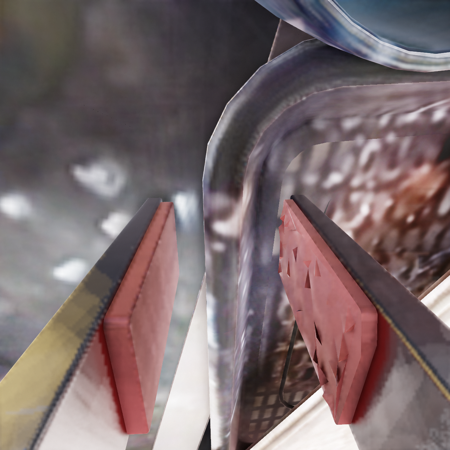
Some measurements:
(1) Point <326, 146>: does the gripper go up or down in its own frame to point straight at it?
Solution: In the gripper's own frame, pointing straight at point <326, 146> requires the gripper to move up.
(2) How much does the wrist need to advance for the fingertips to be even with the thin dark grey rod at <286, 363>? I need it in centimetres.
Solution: Moving straight along its axis, the tool tip reaches the level of the thin dark grey rod at <286, 363> after 3.2 centimetres.
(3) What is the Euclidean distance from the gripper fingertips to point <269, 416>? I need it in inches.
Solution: From the end effector fingertips to point <269, 416> it is 5.8 inches.
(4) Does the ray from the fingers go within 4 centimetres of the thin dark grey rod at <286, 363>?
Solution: no
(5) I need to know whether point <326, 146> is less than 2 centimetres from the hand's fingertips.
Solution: no
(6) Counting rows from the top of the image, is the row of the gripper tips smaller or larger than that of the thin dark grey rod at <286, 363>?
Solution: The row number is smaller for the gripper tips.
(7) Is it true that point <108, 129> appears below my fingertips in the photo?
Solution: No.
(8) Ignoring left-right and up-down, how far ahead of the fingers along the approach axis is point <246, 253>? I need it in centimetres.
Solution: The gripper's remaining advance to be level with point <246, 253> is 0.5 centimetres.
